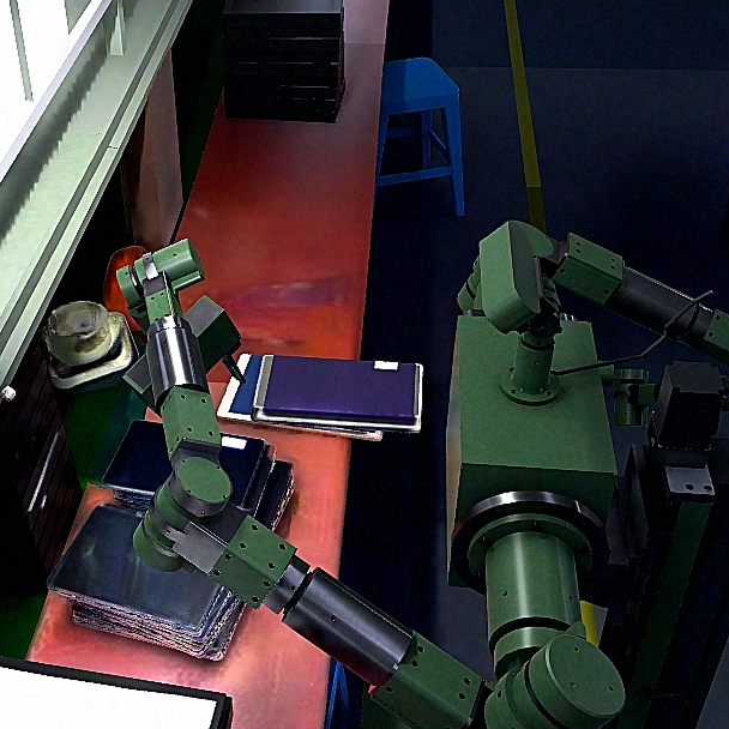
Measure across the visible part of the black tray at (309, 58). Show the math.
True size: about 28.6 cm
Opposite edges: (224, 58), (339, 55)
Apparent size = sqrt((339 - 224)^2 + (58 - 55)^2) = 115 px
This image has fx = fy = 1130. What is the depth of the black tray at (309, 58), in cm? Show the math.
Distance from the camera = focal length * true size / apparent size = 1130 * 28.6 / 115 = 281.0 cm
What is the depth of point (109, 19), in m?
2.247
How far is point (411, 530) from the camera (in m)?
2.695
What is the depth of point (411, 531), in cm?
269.2
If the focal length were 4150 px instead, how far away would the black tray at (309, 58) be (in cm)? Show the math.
Distance from the camera = focal length * true size / apparent size = 4150 * 28.6 / 115 = 1032.1 cm
